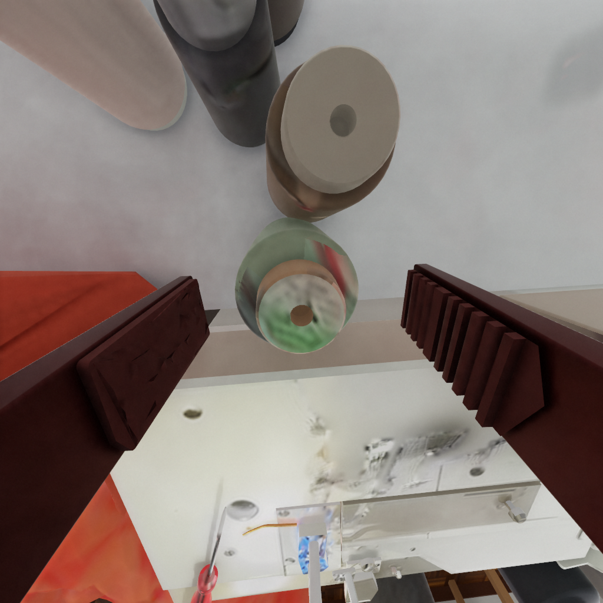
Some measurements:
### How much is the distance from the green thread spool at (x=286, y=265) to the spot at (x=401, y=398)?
0.085 m

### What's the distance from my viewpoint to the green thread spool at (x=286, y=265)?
0.076 m

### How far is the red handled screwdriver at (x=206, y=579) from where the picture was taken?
0.136 m

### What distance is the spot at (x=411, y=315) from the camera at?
0.074 m

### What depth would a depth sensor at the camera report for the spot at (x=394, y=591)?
0.520 m

